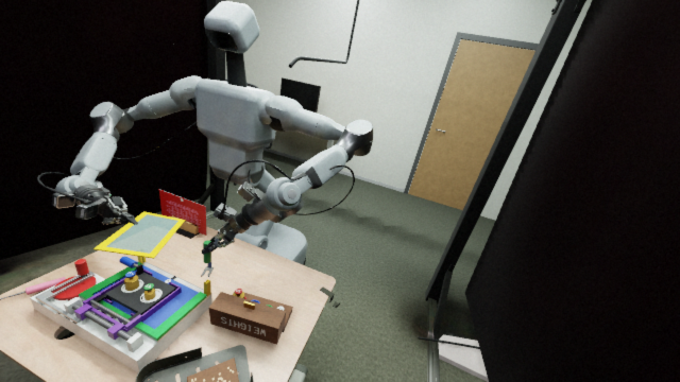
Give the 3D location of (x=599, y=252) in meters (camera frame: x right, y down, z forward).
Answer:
(0.759, 0.178, 0.702)

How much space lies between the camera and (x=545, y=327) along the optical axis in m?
0.83

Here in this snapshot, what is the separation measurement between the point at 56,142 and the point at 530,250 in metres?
2.35

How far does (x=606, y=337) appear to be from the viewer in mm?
606

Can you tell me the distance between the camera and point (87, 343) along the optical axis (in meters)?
0.59

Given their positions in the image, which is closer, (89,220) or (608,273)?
(608,273)

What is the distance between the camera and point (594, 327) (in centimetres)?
64.7

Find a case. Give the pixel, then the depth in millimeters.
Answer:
[236,316], 627 millimeters

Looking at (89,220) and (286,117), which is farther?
(89,220)

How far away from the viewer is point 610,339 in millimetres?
594

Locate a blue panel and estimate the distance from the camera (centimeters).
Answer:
(166, 313), 63.0 centimeters

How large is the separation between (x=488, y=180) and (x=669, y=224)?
819 millimetres

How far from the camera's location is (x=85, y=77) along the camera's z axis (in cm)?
123.4

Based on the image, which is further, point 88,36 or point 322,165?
point 88,36

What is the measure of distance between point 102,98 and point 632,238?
2.26m

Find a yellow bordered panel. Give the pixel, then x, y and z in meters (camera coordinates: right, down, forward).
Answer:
(137, 243), at (-0.553, 0.144, 0.656)

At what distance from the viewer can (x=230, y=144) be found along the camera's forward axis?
1003 mm

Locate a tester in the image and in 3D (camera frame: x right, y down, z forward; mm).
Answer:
(116, 337), at (-516, 339, 555)

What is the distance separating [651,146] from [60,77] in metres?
2.28

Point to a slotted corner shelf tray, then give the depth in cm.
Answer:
(162,371), 56.2 cm

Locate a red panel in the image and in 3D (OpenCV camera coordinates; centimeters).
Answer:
(179, 204), at (-66.9, 5.5, 99.9)

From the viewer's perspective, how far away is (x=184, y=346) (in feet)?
2.04

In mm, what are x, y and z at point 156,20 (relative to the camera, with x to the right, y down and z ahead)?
(-1065, -991, 1397)
